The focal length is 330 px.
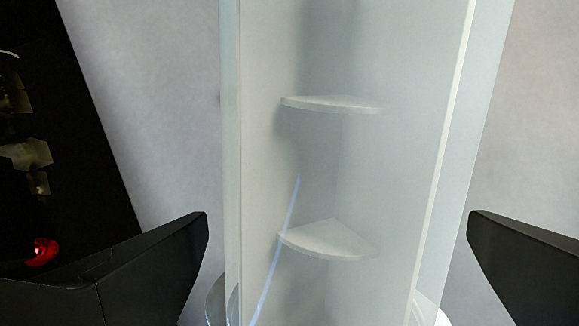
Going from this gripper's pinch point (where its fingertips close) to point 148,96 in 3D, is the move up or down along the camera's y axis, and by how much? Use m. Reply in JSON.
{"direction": "up", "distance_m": 0.066}

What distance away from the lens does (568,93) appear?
0.725 ft

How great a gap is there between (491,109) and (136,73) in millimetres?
243

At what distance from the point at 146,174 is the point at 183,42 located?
95 mm

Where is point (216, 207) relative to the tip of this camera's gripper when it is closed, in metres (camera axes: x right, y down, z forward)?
(-0.062, 0.007, 0.099)

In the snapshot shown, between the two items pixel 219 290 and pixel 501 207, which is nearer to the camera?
pixel 219 290

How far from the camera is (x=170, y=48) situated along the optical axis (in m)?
0.23

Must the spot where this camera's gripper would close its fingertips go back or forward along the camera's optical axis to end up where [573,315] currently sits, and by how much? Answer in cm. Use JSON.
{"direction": "back", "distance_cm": 4.2}

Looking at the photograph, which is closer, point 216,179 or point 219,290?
point 219,290

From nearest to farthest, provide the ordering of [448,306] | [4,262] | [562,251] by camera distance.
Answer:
1. [562,251]
2. [448,306]
3. [4,262]

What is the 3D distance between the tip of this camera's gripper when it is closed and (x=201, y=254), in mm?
45

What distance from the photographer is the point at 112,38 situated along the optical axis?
9.00 inches

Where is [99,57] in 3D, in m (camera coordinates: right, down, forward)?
(-0.132, -0.073, 0.227)

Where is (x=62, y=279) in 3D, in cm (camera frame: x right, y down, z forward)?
(-4.3, 2.2, 6.2)

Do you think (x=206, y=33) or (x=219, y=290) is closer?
(x=219, y=290)

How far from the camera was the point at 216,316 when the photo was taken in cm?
10.7

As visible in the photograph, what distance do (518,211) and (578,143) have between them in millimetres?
63

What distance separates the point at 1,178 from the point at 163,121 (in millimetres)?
351

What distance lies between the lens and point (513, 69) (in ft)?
0.73

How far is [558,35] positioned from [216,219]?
0.873 feet

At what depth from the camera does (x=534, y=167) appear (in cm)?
21.3

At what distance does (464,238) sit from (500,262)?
12.9cm

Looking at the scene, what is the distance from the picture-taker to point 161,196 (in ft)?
0.69

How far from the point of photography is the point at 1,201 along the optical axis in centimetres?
40.6

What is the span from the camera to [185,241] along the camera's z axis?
0.307 feet

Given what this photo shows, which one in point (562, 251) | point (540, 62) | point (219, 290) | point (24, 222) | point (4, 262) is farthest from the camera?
point (24, 222)

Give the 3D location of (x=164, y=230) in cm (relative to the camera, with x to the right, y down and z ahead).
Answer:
(-3.4, 1.9, 9.0)
